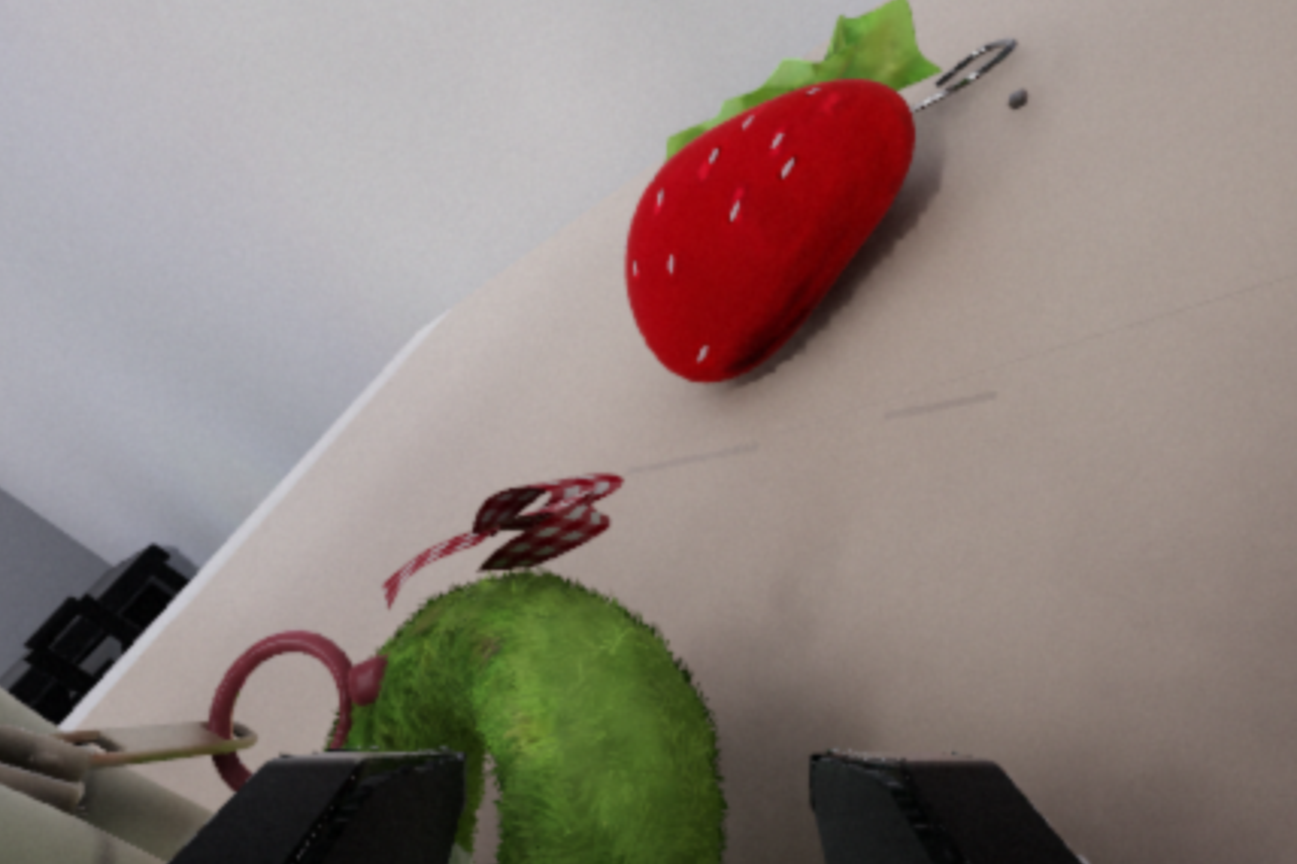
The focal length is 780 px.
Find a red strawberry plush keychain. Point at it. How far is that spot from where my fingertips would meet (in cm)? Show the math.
Where the fingertips would meet: pixel (638, 769), depth ~ 8.3 cm
Red strawberry plush keychain: pixel (695, 262), depth ~ 21.0 cm
Ahead = object depth - fingertip depth = 21.0 - 8.3 = 12.7 cm
Right of the fingertips ~ 1.2 cm
Down from the fingertips ~ -6.9 cm
Total distance = sqrt(ahead**2 + right**2 + down**2) = sqrt(12.7**2 + 1.2**2 + (-6.9)**2) = 14.5 cm
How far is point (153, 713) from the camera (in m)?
0.41
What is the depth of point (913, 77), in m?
0.24
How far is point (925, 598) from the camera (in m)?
0.12
